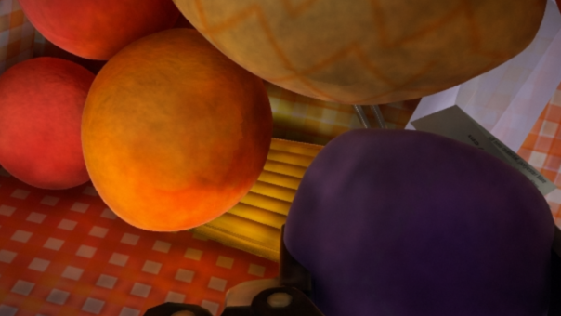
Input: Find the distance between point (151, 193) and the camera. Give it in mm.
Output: Point (151, 193) sits 168 mm from the camera.
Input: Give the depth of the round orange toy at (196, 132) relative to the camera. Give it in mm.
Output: The distance from the camera to the round orange toy at (196, 132) is 162 mm.
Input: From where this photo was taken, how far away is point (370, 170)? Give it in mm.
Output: Seen from the camera, point (370, 170) lies at a depth of 139 mm.
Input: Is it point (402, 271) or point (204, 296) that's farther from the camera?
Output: From the camera's viewpoint, the farther of point (402, 271) and point (204, 296) is point (204, 296).
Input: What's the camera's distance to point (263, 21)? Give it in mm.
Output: Along the camera's viewing axis, point (263, 21) is 142 mm out.
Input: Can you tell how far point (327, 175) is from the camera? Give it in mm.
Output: Relative to the camera, point (327, 175) sits at a depth of 146 mm.
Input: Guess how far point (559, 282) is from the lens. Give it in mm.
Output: The camera is separated from point (559, 282) by 142 mm.
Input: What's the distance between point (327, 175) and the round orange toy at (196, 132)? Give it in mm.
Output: The distance of point (327, 175) from the round orange toy at (196, 132) is about 37 mm.
